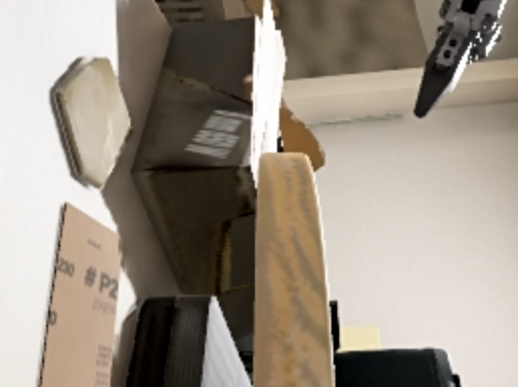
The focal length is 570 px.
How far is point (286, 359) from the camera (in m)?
0.14
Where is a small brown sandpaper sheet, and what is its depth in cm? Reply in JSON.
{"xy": [93, 271], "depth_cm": 34.8}
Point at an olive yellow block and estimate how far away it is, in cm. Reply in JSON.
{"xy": [93, 95], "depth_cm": 35.8}
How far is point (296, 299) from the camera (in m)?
0.14
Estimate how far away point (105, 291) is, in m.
0.36
